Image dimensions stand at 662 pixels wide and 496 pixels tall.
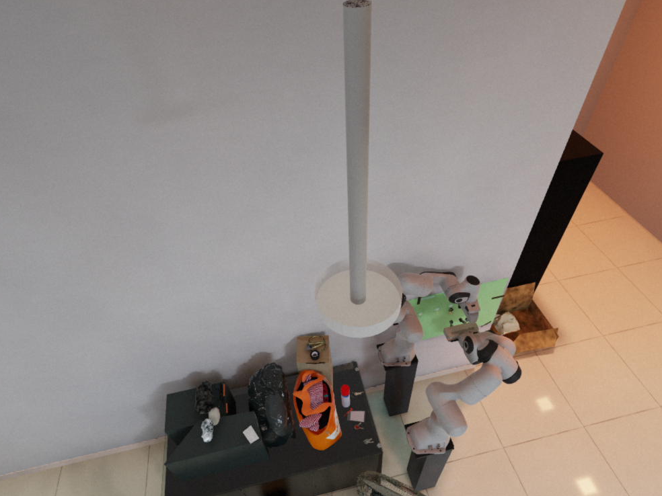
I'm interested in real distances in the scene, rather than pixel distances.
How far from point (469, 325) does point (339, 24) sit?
182.4cm

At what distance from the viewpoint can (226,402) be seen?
2238mm

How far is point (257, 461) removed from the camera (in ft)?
7.40

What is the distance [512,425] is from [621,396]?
85.8 cm

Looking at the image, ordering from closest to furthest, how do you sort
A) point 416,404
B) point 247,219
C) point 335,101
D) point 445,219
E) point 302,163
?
point 335,101
point 302,163
point 247,219
point 445,219
point 416,404

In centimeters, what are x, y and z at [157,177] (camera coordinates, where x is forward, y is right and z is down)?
(145.9, -62.4, -25.5)

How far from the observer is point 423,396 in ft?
10.05

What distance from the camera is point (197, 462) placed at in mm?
2077

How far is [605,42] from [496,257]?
111.1 cm

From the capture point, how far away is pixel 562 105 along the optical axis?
1644 millimetres

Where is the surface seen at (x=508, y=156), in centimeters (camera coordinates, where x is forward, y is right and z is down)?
(176.8, 76.6, -39.2)

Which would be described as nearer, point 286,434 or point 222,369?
point 286,434

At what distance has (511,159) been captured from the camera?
70.17 inches

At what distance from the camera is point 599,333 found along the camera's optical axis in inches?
132.67

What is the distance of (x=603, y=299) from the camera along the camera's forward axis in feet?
11.81

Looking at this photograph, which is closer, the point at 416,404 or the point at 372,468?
the point at 372,468

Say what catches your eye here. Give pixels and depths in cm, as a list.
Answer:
- brown cardboard box [323, 368]: 226.4 cm
- orange bag [320, 443]: 221.7 cm

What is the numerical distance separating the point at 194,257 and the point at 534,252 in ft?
8.38
